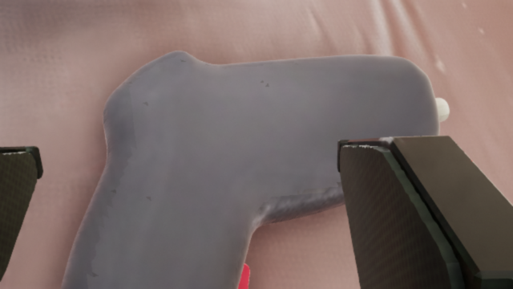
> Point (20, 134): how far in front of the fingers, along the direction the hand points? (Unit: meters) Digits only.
0.08
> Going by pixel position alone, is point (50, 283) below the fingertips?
yes
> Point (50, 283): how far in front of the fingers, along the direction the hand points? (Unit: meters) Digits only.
0.05
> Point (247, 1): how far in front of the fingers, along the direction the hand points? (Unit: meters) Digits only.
0.15
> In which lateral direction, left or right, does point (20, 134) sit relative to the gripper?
left
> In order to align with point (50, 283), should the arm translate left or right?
left
